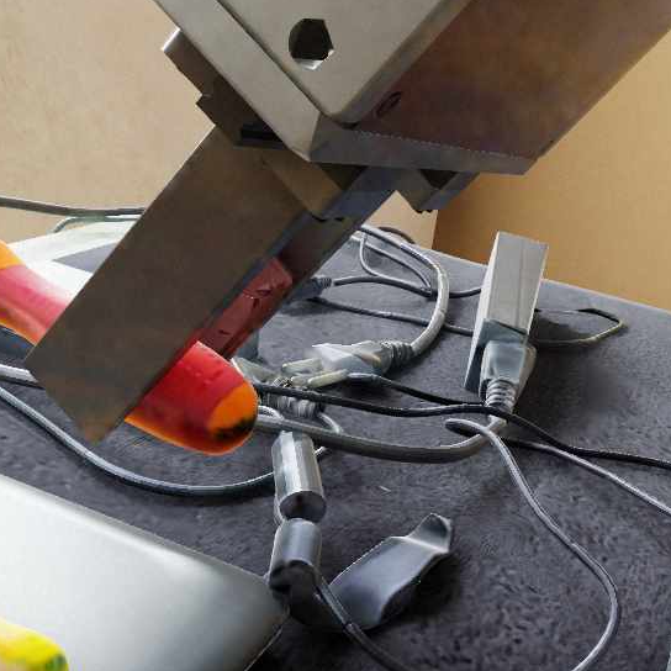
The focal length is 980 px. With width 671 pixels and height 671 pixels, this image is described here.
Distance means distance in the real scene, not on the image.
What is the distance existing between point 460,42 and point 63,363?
112 mm

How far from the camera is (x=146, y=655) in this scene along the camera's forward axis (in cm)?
21.4

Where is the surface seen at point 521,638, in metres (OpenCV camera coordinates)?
(0.051, 0.082, 0.259)

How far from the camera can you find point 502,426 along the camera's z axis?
358 millimetres

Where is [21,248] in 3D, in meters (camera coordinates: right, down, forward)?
(-0.170, -0.047, 0.554)

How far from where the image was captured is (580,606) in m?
0.28

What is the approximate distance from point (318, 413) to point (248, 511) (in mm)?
58

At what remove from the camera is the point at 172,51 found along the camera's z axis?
0.16 m

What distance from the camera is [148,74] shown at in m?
1.28

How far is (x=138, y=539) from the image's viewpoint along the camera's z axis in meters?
0.25

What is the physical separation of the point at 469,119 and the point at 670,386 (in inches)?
13.47

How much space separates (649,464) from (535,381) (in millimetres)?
88

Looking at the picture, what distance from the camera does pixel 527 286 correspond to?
459 mm

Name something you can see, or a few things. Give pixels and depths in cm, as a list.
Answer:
- cable strap (360, 596): 26.5 cm

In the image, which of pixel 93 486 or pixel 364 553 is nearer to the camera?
pixel 364 553

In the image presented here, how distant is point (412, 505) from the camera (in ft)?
1.05
